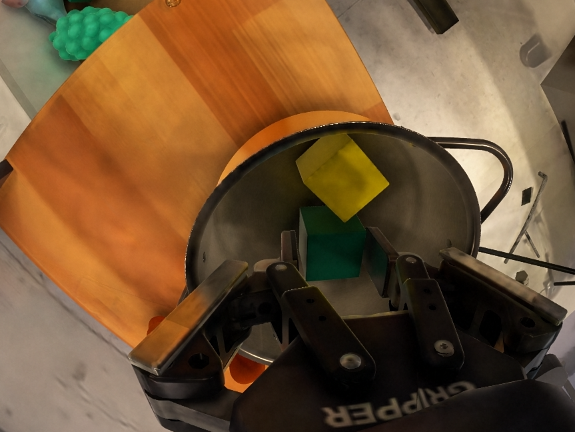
Please report the distance between the lens and the yellow cube at [351, 179]. Tell me briefly.
Answer: 5.4 inches from the camera.
At what distance from the camera does pixel [16, 187] appear? Tell me briefly.
Answer: Close to 5.9 inches.
is the camera less than 10 inches away from pixel [210, 156]
(yes/no)
Answer: yes
From the camera, how far is pixel [300, 194]? Tell me briefly.
Answer: It's about 6.8 inches away.
Of pixel [417, 41] and pixel [178, 55], which is a longer way from the camera? Tell me briefly.
Answer: Pixel [417, 41] sits farther back.
Tell me whether pixel [354, 219] is closer to the camera than pixel [432, 51]. (yes/no)
Answer: yes
